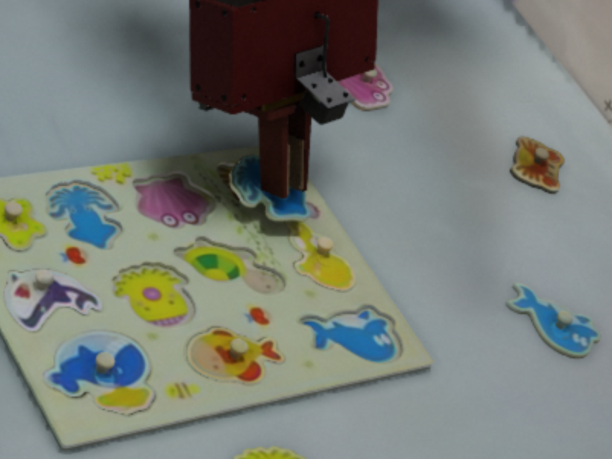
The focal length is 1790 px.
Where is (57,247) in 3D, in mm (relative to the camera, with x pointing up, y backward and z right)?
(-12, -1204, -167)

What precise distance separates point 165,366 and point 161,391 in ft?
0.07

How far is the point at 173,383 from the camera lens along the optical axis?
45.49 inches

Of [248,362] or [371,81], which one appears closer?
[248,362]

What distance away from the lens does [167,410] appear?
1137 millimetres

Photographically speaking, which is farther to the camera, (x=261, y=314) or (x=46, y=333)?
(x=261, y=314)

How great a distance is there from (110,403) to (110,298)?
3.59 inches

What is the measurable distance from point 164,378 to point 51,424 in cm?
9.0

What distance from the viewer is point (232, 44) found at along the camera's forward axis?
1176 mm

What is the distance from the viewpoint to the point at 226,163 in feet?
4.37

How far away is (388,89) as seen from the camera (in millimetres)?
1481

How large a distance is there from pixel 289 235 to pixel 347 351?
0.359 ft

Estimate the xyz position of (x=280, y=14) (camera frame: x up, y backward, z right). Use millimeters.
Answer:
(144, -1200, -17)

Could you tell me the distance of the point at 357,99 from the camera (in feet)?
4.77

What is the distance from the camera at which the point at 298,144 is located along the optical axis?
127.3 cm

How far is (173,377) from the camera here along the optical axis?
1159 mm

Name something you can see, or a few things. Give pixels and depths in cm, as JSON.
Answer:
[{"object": "cream ocean puzzle board", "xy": [171, 220], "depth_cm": 127.0}]

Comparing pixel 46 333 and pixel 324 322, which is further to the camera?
pixel 324 322
